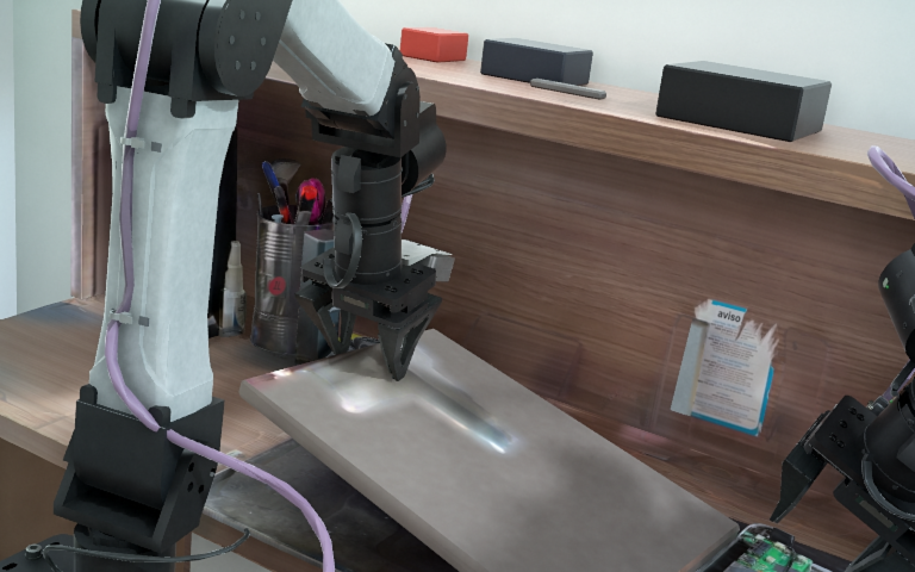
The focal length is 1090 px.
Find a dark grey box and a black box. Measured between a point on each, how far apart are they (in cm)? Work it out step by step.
Dark grey box: at (496, 54), depth: about 106.8 cm
Black box: at (755, 112), depth: about 89.0 cm
Offset in the image plane: about 22.4 cm
Depth offset = 106.8 - 89.0 = 17.8 cm
Distance = sqrt(offset in the image plane^2 + depth offset^2) = sqrt(22.4^2 + 17.8^2) = 28.6 cm
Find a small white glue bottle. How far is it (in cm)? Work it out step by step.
Position in the image: (235, 324)
Edge pixels: (232, 256), (232, 335)
Size in the image = 335 - 256 = 79 px
Actual size: about 9.4 cm
Distance from the camera = focal length * actual size / size in the image = 1090 * 9.4 / 79 = 129.7 cm
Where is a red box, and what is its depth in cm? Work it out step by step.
Position in the image: (447, 48)
Edge pixels: (400, 45), (468, 45)
Size in the image = 468 - 400 = 68 px
Actual size: about 7.5 cm
Distance from the camera = focal length * actual size / size in the image = 1090 * 7.5 / 68 = 120.2 cm
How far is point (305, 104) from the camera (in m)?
0.835
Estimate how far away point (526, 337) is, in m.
1.210
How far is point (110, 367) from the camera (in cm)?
63.8
